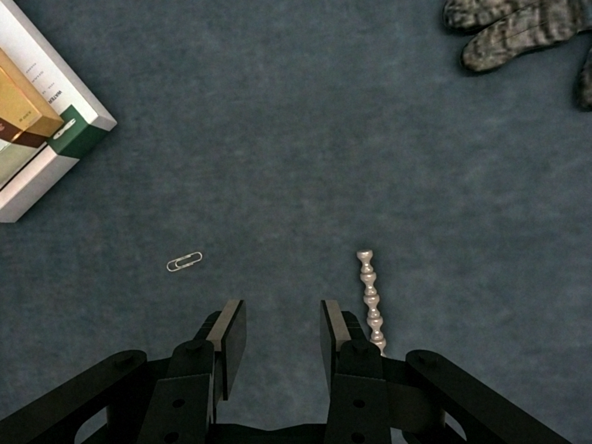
> Tell me how far into the scene pixel (96, 357) sits, measured from the camera.
247 mm
> Tell me how far into the scene pixel (443, 119) sits, measured from the camera.
221 mm
> Tell me how far into the scene pixel (531, 406) sits, measured from the camera.
228 mm
> Tell me how far into the scene pixel (388, 162) sits, measured from the camera.
225 mm
> Tell me how far into the scene pixel (185, 265) sits, measured from the camera.
238 mm
